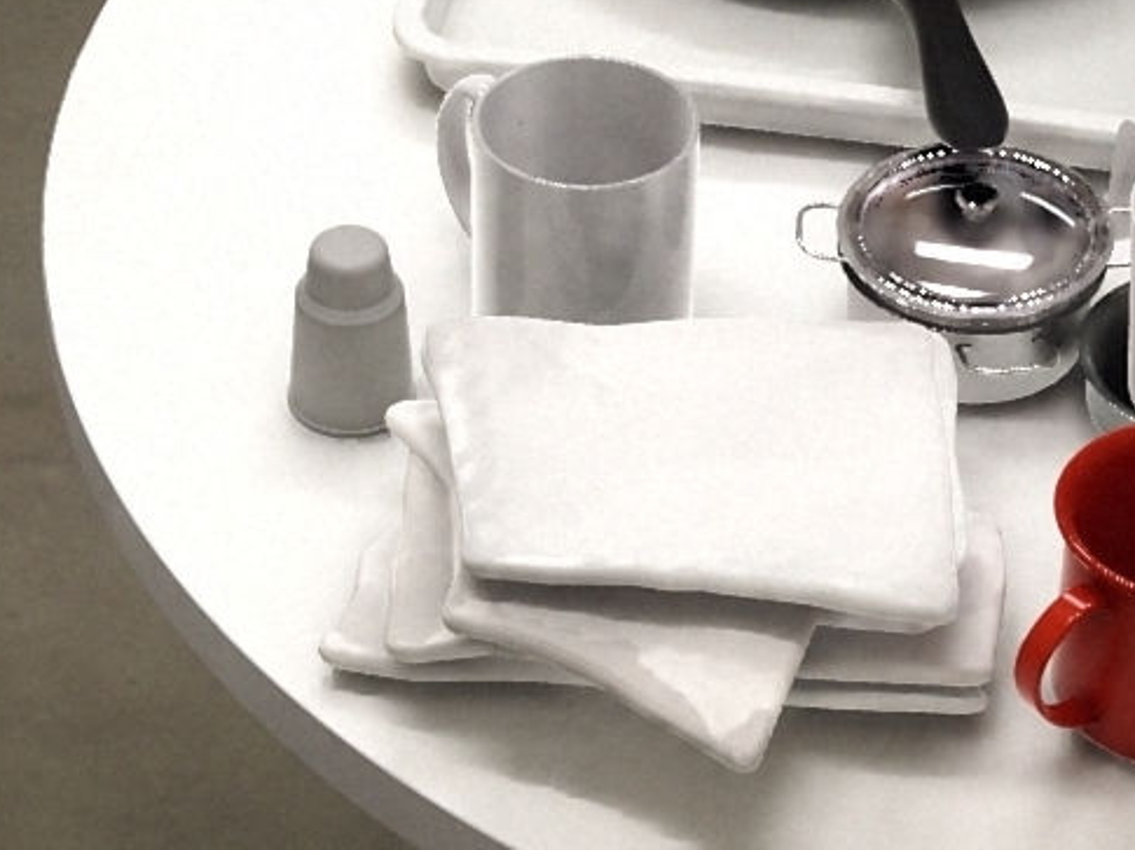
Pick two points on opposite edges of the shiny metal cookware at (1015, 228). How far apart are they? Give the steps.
Real size ≈ 9.5 cm
Endpoints: (845, 228), (1108, 228)
Size in pixels = 1108 − 845 = 263 px
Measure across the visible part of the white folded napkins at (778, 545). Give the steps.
Real size ≈ 21.2 cm
Endpoints: (379, 534), (1003, 552)
Size in pixels = √((1003 − 379)² + (552 − 534)²) = 624 px
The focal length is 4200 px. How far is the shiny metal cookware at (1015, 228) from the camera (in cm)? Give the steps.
Depth = focal length × real size ÷ size in pixels = 4200 × 9.5 ÷ 263 = 151.7 cm
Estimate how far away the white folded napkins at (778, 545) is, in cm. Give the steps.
Depth = focal length × real size ÷ size in pixels = 4200 × 21.2 ÷ 624 = 142.7 cm
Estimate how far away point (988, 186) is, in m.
1.52
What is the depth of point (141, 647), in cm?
244.7
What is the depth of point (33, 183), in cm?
281.0
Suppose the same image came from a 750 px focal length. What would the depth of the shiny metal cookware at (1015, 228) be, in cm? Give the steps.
Depth = focal length × real size ÷ size in pixels = 750 × 9.5 ÷ 263 = 27.1 cm
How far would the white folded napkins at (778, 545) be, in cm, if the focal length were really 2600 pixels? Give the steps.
Depth = focal length × real size ÷ size in pixels = 2600 × 21.2 ÷ 624 = 88.3 cm
